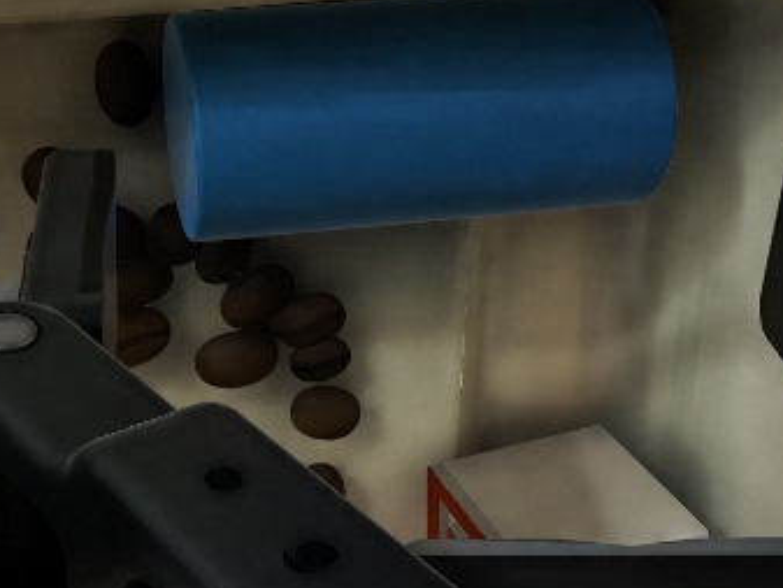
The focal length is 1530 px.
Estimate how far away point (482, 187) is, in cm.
18.7
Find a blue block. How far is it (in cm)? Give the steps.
Position in the image: (465, 70)
Edge pixels: (164, 129), (675, 89)
Span in pixels = sqrt((675 - 164)**2 + (129 - 89)**2) = 513 px
Actual span ~ 6.2 cm
Distance from the camera = focal length * actual span / span in pixels = 1530 * 6.2 / 513 = 18.5 cm
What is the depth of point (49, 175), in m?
0.150
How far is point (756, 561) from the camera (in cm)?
9.7
